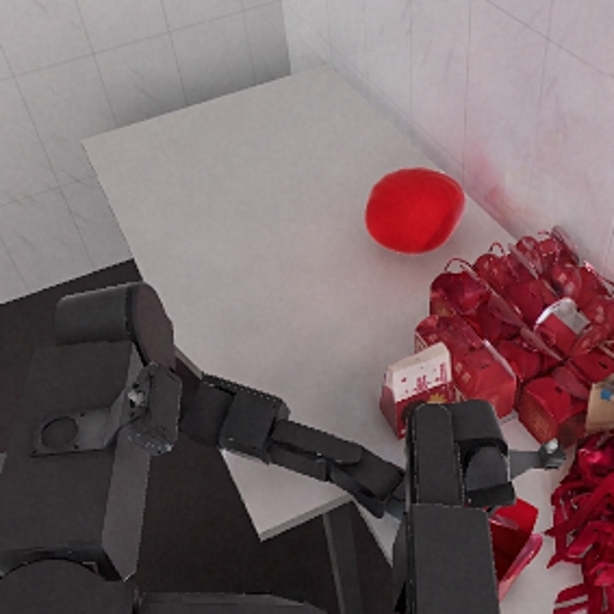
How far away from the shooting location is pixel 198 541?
2067mm

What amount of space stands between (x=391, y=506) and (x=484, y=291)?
500 mm

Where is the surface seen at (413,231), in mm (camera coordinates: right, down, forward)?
(223, -155, 1611)

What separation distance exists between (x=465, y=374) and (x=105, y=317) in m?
0.638

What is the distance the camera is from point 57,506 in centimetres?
71.9

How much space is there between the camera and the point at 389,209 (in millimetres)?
1623

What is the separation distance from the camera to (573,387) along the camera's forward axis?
49.02 inches

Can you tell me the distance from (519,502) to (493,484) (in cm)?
19.6

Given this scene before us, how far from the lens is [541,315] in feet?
4.445

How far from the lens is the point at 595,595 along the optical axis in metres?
1.082

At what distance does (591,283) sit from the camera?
1442 millimetres

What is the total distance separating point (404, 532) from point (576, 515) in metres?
0.536

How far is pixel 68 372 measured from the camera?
0.849 metres

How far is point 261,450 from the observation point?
1212 millimetres

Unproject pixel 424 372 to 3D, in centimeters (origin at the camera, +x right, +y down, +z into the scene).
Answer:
(19.8, 11.1, 127.5)

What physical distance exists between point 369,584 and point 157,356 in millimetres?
1218

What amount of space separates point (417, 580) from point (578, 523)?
1.863ft

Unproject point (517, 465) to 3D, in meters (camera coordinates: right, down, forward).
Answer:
(0.265, 0.199, 0.940)

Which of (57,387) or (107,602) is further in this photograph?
(57,387)
